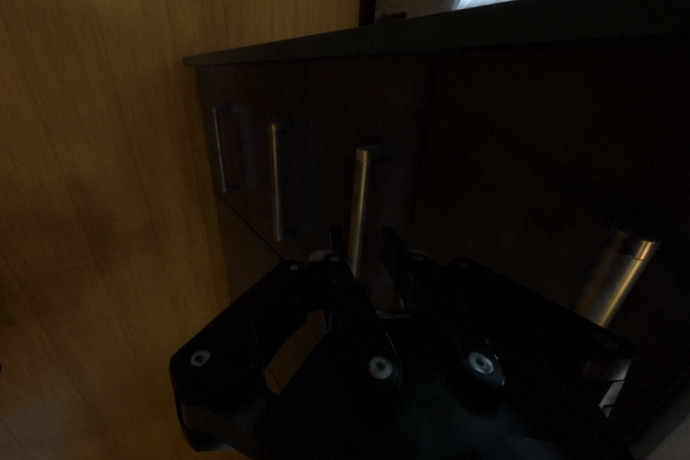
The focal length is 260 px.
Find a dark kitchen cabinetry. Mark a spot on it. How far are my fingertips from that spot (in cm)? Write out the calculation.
Where the fingertips would meet: pixel (360, 242), depth ≈ 16.5 cm
Dark kitchen cabinetry: pixel (211, 82), depth ≈ 53.7 cm
Forward = object depth − fingertip depth = 53.7 − 16.5 = 37.2 cm
Right of the fingertips ≈ -27.6 cm
Down from the fingertips ≈ -26.2 cm
Straight-line distance = √(forward² + right² + down²) = √(37.2² + (-27.6)² + (-26.2)²) = 53.2 cm
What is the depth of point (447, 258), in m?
0.20
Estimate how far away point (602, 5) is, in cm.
11.6
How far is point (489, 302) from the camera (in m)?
0.11
